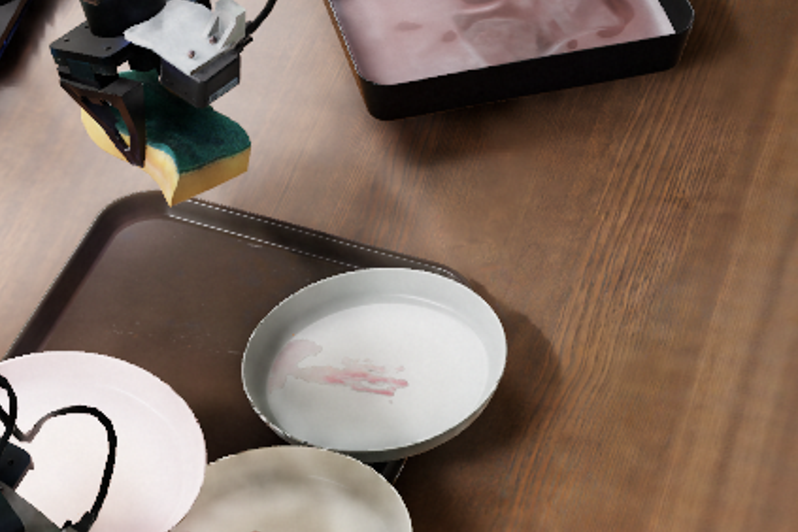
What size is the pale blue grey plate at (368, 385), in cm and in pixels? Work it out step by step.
Actual size ≈ 18.4 cm
Edges: (241, 365), (505, 365)
Size in the image = 505 - 241 = 264 px
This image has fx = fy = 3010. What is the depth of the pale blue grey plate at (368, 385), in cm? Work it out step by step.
Depth = focal length * actual size / size in the image = 3010 * 18.4 / 264 = 209.8 cm
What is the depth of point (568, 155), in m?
2.27
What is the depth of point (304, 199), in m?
2.25
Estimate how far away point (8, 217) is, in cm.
224.3
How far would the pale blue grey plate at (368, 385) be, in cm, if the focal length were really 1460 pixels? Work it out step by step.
Depth = focal length * actual size / size in the image = 1460 * 18.4 / 264 = 101.8 cm
